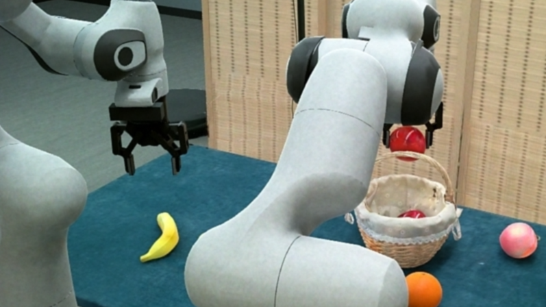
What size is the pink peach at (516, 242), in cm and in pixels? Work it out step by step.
Physical size ≈ 7.4 cm
Edge pixels: (506, 253), (531, 228)
Size in the image = sqrt((531 - 506)^2 + (253 - 228)^2) = 35 px
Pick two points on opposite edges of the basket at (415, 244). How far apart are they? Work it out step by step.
Physical size ≈ 23.9 cm
Edge pixels: (382, 154), (428, 260)
Size in the image = sqrt((428 - 382)^2 + (260 - 154)^2) = 116 px
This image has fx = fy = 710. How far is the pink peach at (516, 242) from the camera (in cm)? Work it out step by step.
Depth = focal length * physical size / size in the image = 710 * 7.4 / 35 = 150.1 cm
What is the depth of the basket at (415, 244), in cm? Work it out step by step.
Depth = focal length * physical size / size in the image = 710 * 23.9 / 116 = 146.3 cm
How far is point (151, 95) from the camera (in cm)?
123.7
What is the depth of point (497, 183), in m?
2.23
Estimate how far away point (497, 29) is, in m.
2.07
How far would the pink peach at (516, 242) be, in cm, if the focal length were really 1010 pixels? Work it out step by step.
Depth = focal length * physical size / size in the image = 1010 * 7.4 / 35 = 213.5 cm
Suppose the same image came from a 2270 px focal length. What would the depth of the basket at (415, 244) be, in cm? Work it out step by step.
Depth = focal length * physical size / size in the image = 2270 * 23.9 / 116 = 467.7 cm
